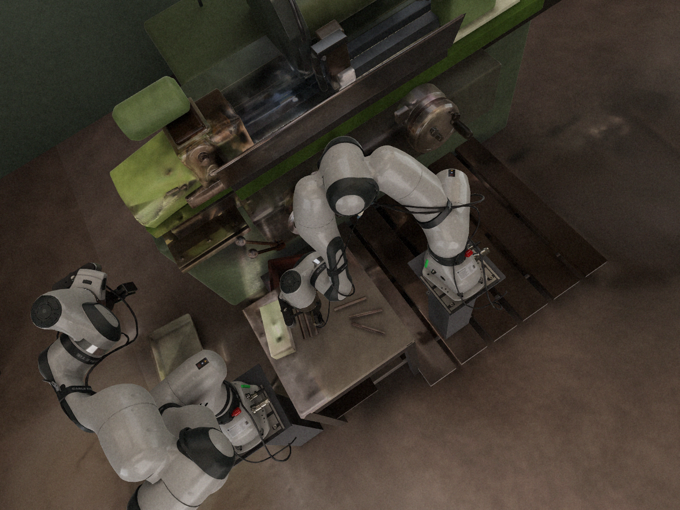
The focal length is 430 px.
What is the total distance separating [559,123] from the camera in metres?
2.553

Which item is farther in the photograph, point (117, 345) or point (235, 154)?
point (117, 345)

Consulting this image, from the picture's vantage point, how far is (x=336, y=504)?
1.962 metres

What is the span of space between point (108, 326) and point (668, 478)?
2.176 metres

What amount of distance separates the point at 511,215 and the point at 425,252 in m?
0.950

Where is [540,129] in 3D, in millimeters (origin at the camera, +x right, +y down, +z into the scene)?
(1192, -747, 2561)

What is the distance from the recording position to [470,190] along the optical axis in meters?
2.332

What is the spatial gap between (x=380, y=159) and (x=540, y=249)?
1.458 meters

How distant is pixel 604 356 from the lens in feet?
6.576

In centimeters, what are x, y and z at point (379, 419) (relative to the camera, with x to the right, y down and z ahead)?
(19.1, 79.4, 207.5)

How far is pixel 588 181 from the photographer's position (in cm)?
237.0

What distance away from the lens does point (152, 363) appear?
241.8 cm

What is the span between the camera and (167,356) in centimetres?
241.3

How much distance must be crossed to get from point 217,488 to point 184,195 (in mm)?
977

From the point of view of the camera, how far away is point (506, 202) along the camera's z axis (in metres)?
2.411

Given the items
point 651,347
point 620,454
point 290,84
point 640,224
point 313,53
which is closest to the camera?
point 313,53

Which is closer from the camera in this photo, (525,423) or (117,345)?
(525,423)
